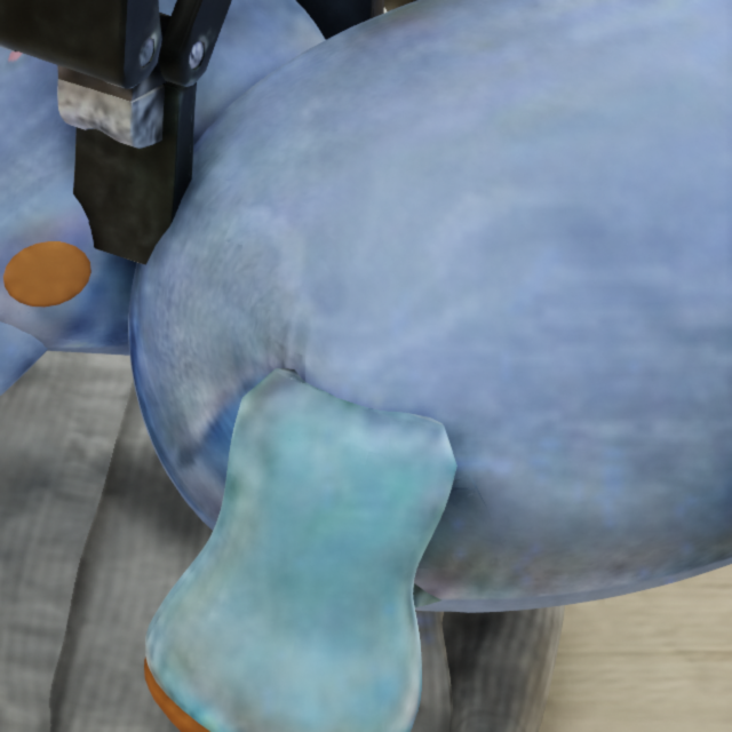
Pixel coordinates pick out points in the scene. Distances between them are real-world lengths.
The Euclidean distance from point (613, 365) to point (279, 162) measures 7.0 cm.
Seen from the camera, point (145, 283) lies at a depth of 49.7 cm.
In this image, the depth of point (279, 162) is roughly 47.9 cm.
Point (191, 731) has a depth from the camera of 46.2 cm.
